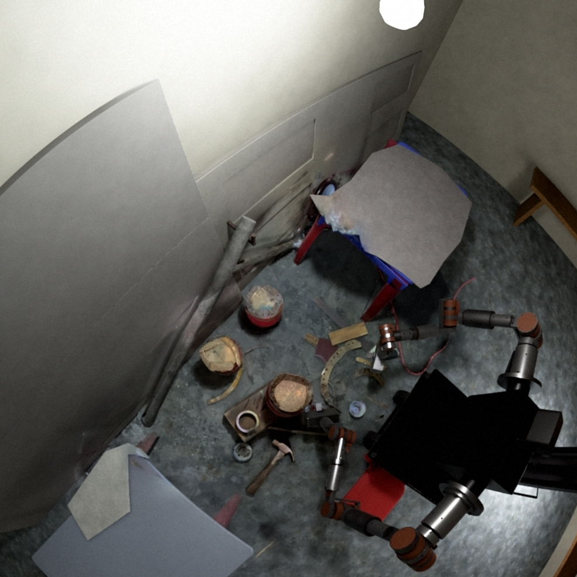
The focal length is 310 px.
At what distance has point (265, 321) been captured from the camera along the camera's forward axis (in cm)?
137.8

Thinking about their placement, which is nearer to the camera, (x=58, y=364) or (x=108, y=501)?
(x=58, y=364)

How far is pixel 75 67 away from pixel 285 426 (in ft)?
5.025

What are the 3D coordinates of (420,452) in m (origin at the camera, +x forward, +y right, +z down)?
(1.065, 0.541, 0.676)

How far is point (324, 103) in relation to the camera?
1.125 metres

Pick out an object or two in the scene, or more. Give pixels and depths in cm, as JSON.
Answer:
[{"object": "beige hide", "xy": [94, 512], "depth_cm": 71.6}, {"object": "long grey pole", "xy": [189, 331], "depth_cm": 115.3}, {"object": "small red drum", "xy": [298, 389], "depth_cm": 115.9}]

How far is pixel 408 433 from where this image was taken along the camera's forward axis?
109.0cm

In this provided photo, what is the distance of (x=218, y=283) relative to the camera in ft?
3.648

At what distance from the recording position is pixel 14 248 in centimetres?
42.9

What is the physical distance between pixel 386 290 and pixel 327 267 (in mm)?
503

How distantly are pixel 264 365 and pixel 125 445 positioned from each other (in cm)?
79.6

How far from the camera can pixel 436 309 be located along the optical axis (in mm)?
1723

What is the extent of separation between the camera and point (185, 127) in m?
0.704

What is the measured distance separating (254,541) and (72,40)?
1880mm

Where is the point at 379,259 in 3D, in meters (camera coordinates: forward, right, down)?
(1.204, 0.369, -0.118)

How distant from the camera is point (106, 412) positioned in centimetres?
106.1

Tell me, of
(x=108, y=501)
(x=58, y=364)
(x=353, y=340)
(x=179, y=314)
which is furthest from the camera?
(x=353, y=340)

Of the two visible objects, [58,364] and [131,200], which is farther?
[58,364]
